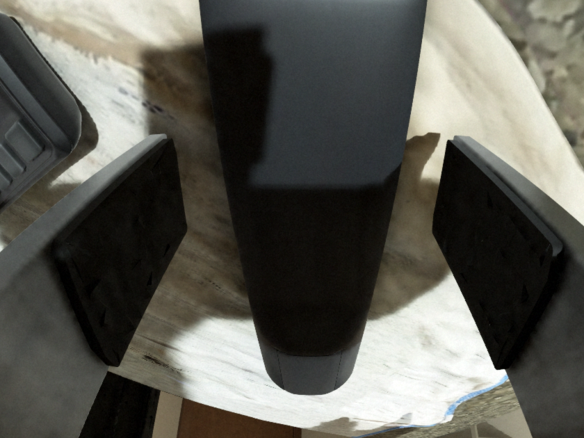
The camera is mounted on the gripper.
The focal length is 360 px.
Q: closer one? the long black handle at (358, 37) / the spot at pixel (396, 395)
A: The long black handle at (358, 37) is closer.
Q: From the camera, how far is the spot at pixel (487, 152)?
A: The spot at pixel (487, 152) sits about 63 mm away.
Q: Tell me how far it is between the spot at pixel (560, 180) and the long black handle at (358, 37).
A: About 78 mm.
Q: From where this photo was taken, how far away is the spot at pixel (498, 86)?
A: It's roughly 73 mm from the lens.
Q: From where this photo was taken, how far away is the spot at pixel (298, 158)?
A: I'd say 81 mm.
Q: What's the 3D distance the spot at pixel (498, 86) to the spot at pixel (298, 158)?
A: ~52 mm
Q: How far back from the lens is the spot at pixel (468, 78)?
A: Close to 74 mm.
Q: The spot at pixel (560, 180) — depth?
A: About 89 mm from the camera.
